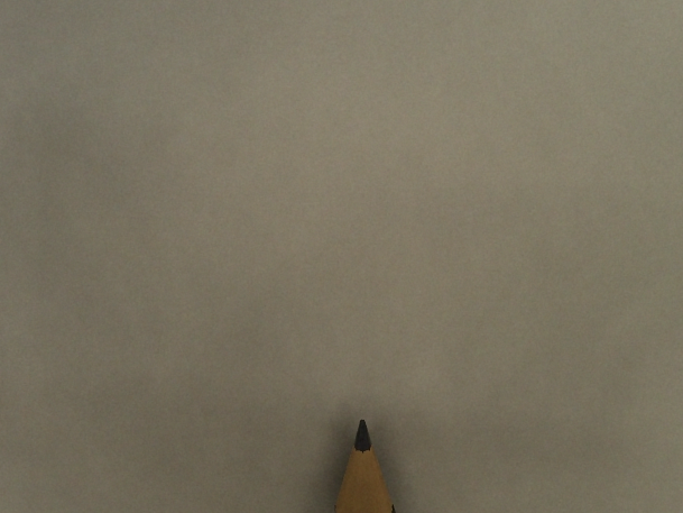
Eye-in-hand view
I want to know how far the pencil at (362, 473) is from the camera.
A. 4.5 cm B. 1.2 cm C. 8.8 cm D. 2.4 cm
C
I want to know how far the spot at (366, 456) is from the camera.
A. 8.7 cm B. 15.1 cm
A
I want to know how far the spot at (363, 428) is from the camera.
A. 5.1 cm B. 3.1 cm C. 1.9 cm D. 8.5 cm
D
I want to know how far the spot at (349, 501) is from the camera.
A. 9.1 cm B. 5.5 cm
A
